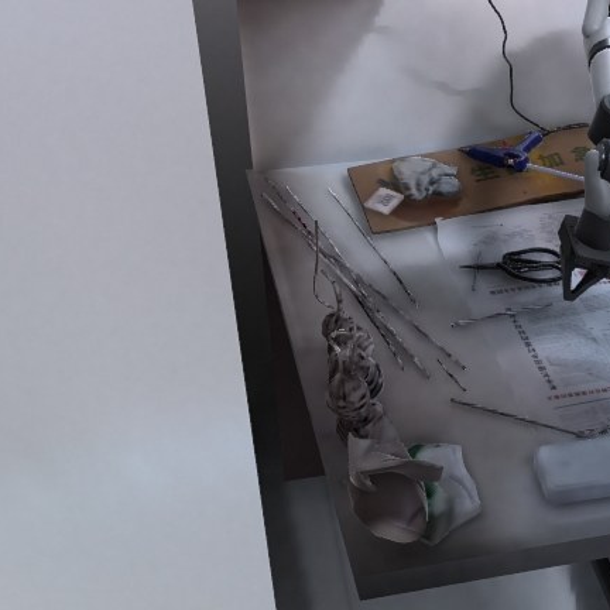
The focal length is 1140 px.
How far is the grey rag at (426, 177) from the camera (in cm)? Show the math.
Real span ≈ 9.7 cm
Edge pixels: (396, 182), (456, 173)
Span in pixels = √((456 - 396)² + (182 - 173)²) = 61 px
Depth = focal length · real span / span in pixels = 1140 · 9.7 / 61 = 181.3 cm
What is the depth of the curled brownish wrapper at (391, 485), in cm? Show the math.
Real span ≈ 12.0 cm
Edge pixels: (347, 448), (427, 516)
Span in pixels = √((427 - 347)² + (516 - 448)²) = 105 px
Depth = focal length · real span / span in pixels = 1140 · 12.0 / 105 = 130.3 cm
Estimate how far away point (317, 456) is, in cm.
234.1
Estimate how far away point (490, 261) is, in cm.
171.3
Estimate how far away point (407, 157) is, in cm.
191.2
